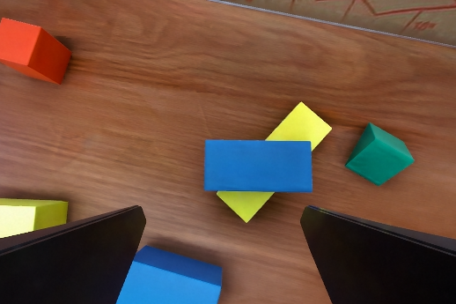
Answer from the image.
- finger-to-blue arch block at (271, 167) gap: 4 centimetres
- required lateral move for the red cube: left
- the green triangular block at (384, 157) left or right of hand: right
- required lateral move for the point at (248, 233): right
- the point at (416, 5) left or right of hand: right
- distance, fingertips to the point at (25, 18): 23 centimetres
